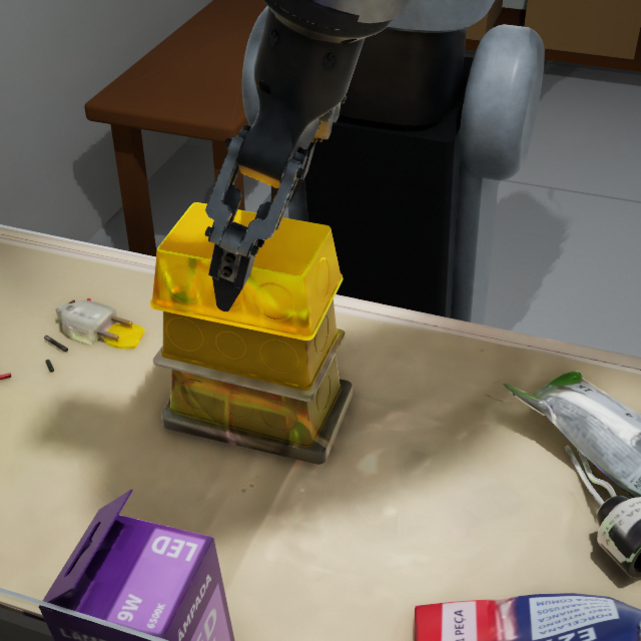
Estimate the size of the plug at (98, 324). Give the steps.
Actual size ≈ 7.1 cm
Endpoints: (56, 310), (141, 338)
Size in pixels = √((141 − 56)² + (338 − 310)²) = 89 px
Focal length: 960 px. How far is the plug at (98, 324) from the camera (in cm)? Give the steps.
Distance = focal length × actual size ÷ size in pixels = 960 × 7.1 ÷ 89 = 76.6 cm
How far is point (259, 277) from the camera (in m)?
0.55
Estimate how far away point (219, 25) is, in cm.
230.6
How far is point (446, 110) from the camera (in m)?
0.90
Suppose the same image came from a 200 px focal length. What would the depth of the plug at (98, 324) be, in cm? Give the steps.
Distance = focal length × actual size ÷ size in pixels = 200 × 7.1 ÷ 89 = 16.0 cm
